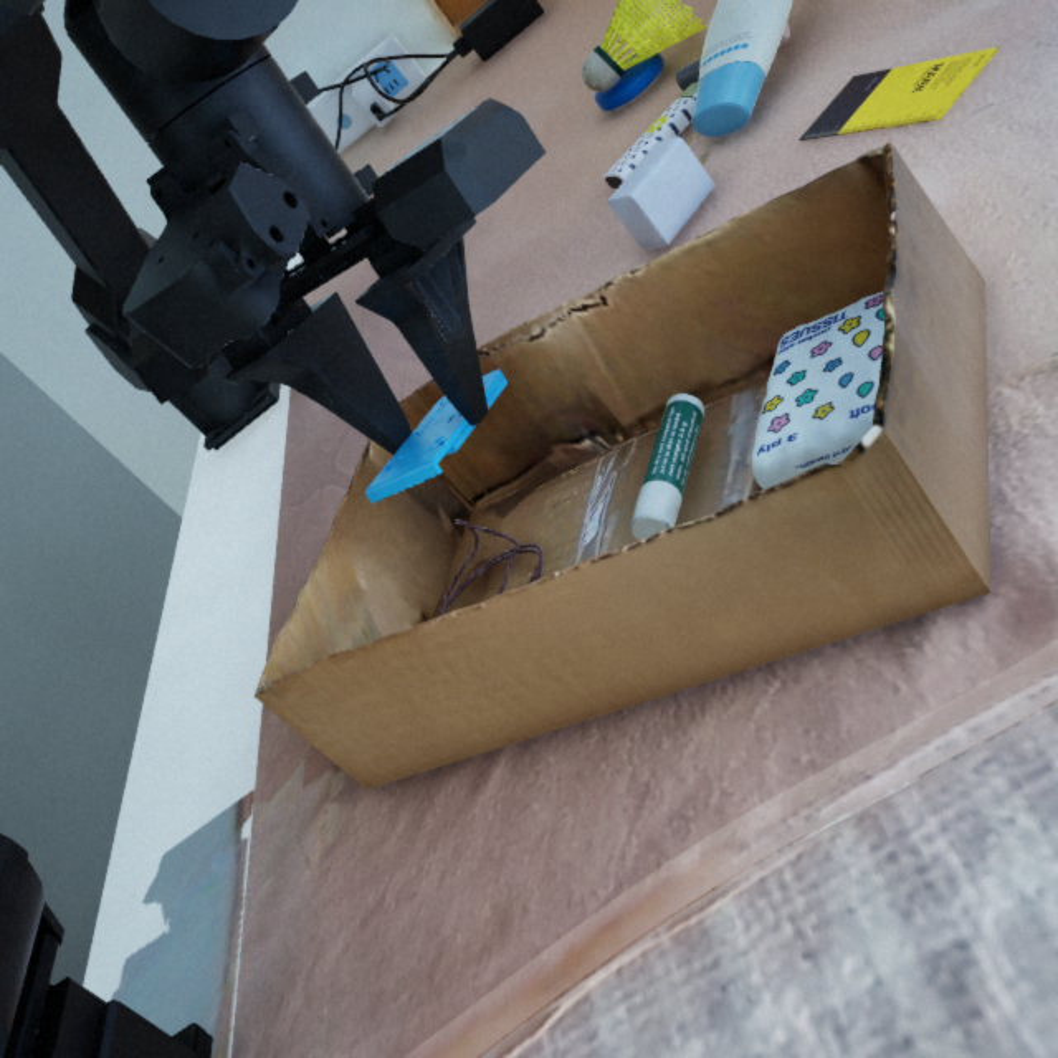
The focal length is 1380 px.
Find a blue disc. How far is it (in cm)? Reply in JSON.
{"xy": [610, 101], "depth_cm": 94.3}
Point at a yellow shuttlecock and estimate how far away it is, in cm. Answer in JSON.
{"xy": [594, 66], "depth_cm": 93.0}
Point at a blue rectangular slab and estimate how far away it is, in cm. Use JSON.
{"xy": [397, 475], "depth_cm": 53.1}
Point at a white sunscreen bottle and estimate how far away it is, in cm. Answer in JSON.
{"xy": [748, 37], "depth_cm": 78.1}
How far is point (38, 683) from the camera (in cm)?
178.0
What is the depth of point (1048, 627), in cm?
38.2
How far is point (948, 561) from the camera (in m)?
0.399
